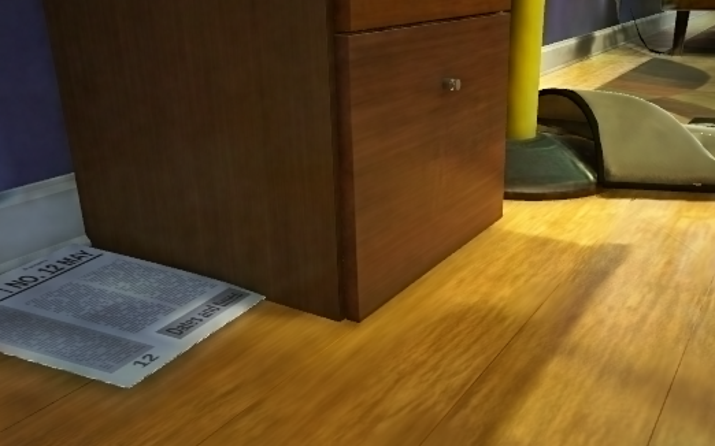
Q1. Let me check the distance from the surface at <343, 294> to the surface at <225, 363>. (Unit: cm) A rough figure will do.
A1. ~13 centimetres.

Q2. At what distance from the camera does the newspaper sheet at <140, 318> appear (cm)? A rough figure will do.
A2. ~64 centimetres.

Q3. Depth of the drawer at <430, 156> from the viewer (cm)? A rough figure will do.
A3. ~71 centimetres.

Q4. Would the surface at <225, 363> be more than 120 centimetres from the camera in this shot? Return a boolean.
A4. False

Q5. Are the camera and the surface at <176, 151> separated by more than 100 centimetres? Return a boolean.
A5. False

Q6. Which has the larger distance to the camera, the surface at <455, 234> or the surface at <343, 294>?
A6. The surface at <455, 234>.

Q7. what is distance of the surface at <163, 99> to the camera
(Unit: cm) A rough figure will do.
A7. ~69 centimetres.

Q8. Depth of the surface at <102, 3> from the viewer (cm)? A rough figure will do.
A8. ~70 centimetres.

